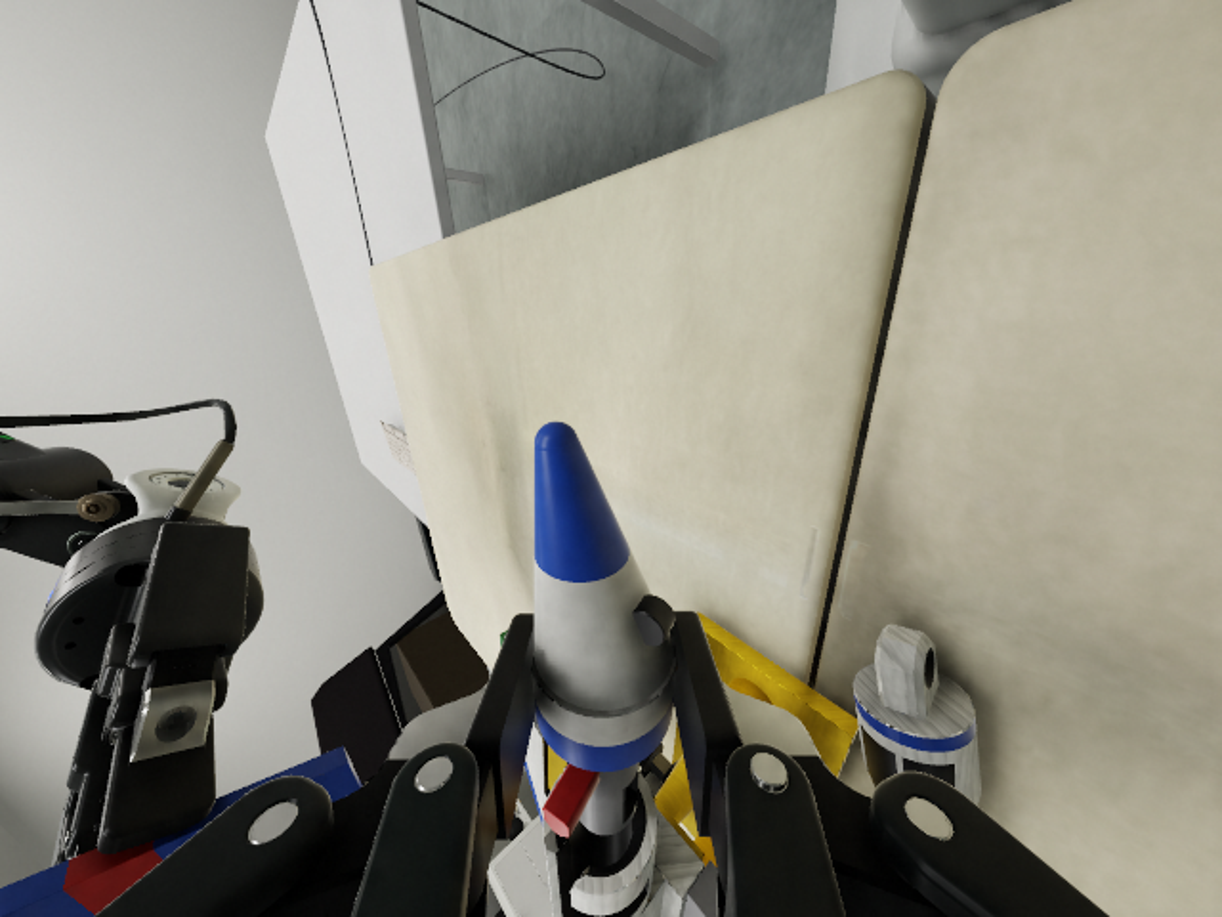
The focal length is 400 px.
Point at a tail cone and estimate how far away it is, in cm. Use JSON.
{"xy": [629, 698], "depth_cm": 8.4}
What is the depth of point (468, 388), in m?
0.41
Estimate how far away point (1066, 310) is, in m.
0.11
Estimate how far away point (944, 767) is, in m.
0.13
